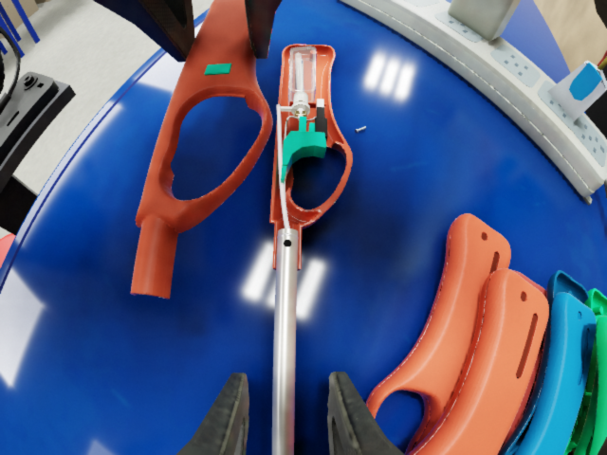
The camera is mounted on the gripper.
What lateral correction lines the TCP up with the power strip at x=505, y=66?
Right: 16.1 centimetres.
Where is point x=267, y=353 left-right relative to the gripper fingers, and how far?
Left: 0.9 centimetres.
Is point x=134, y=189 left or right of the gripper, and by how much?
Left: 8.1 centimetres.
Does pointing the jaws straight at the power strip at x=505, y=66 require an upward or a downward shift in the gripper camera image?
Up.
